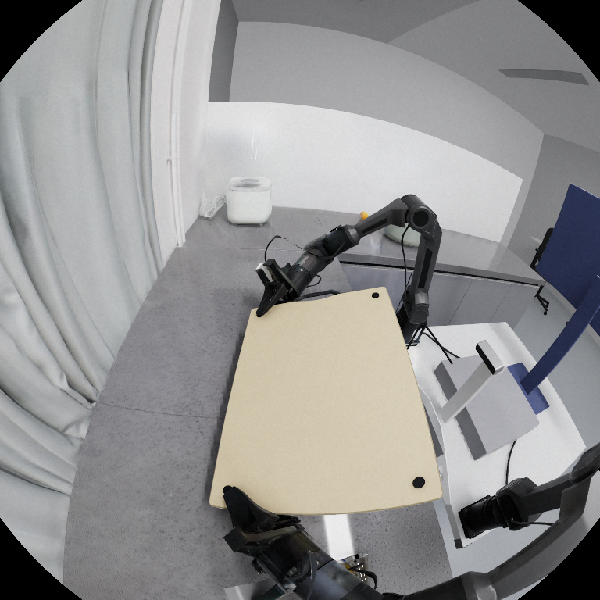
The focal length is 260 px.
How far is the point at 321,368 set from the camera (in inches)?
14.44

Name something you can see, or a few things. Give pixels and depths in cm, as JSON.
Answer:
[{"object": "light wooden cutting board", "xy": [357, 448], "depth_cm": 26.1}, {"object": "rice cooker", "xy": [252, 191], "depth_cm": 101.6}]

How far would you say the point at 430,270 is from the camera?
0.59 metres

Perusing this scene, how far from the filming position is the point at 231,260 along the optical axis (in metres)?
0.85

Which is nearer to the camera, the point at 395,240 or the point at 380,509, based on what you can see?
the point at 380,509

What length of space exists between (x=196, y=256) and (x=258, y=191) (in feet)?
1.33

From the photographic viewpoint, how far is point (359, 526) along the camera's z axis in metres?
0.28

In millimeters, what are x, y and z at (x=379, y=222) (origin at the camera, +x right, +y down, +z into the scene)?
(177, -173, 533)

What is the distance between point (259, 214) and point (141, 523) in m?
1.13

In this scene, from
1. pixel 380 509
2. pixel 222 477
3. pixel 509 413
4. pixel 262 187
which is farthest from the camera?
pixel 262 187

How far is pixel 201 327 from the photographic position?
58.7 centimetres

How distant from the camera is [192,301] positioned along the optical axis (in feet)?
2.17

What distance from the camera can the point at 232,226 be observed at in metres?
1.10

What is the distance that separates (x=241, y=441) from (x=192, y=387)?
20.3cm

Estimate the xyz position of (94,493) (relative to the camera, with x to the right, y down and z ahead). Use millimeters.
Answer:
(-341, 322, 237)

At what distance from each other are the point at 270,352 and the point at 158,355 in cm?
28.1

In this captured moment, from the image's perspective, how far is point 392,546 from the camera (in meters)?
0.25

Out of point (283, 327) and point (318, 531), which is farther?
point (283, 327)
